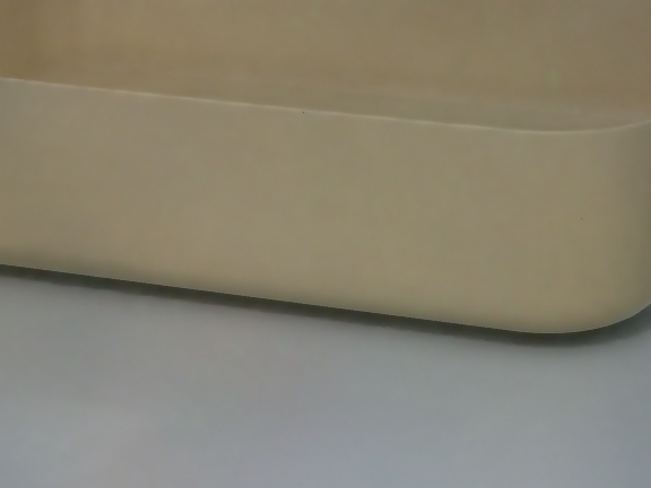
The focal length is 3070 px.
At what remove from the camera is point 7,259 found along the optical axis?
1.175 meters

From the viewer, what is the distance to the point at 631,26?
1.299 metres

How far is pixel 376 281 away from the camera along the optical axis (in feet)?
3.650

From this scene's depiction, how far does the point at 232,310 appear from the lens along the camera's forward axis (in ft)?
3.758

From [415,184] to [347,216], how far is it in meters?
0.031

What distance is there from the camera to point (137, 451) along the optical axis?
1.028 m

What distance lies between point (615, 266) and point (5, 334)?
22.5 cm

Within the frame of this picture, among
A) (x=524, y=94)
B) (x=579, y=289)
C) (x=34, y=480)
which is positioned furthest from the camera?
(x=524, y=94)

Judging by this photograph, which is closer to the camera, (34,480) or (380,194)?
(34,480)

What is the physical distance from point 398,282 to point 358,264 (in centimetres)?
1.6

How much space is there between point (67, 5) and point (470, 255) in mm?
350

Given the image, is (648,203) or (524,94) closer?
(648,203)

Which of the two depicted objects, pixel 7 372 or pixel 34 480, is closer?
pixel 34 480

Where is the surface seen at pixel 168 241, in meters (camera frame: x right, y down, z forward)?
(-0.058, -0.001, 1.140)

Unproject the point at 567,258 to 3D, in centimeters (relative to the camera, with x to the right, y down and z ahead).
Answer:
(8.6, 0.5, 108.5)

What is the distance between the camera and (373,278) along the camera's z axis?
1.112 metres

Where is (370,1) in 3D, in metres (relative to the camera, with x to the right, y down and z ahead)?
(0.020, -0.106, 1.343)

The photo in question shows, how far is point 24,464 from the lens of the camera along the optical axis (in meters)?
1.019

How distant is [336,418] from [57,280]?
0.173 m

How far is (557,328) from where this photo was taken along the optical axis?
3.604 feet

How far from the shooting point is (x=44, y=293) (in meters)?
1.166

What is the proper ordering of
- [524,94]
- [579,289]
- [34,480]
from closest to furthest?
1. [34,480]
2. [579,289]
3. [524,94]

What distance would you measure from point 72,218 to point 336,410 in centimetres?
15.4
